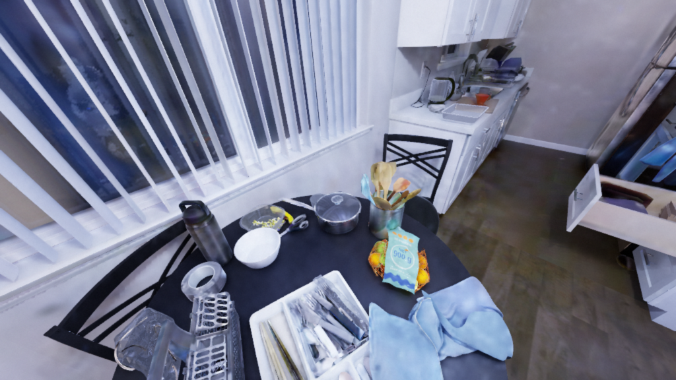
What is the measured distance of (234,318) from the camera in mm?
565

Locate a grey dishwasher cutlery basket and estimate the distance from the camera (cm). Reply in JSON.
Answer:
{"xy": [215, 346], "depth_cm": 46.3}

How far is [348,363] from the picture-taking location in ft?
1.65

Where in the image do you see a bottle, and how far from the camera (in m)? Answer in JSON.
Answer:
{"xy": [220, 250], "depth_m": 0.748}

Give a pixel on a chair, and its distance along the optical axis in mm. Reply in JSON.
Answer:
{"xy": [423, 215], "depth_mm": 1349}

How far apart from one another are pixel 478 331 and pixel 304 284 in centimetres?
50.8

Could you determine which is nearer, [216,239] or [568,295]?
[216,239]

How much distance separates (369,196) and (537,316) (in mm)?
1384

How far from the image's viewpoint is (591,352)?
3.650 feet

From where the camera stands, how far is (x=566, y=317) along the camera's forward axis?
4.109 feet

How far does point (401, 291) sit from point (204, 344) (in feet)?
1.81

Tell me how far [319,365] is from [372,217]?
48.6 cm

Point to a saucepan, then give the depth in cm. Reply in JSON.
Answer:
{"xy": [335, 230], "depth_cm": 86.6}

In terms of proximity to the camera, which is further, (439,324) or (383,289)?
(383,289)

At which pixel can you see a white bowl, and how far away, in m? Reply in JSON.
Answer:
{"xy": [265, 244], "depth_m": 0.846}

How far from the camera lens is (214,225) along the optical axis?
2.314ft

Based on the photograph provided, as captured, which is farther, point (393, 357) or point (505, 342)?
point (505, 342)

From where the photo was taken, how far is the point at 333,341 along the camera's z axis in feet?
1.83

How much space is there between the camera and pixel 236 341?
1.708 feet

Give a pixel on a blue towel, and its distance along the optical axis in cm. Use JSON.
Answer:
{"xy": [445, 315], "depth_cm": 60.9}

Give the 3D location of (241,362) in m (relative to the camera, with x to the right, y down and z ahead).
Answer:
(-0.240, 0.428, 0.521)

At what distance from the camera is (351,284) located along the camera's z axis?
706mm

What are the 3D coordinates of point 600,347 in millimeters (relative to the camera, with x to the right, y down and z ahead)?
(1410, 846, 1129)
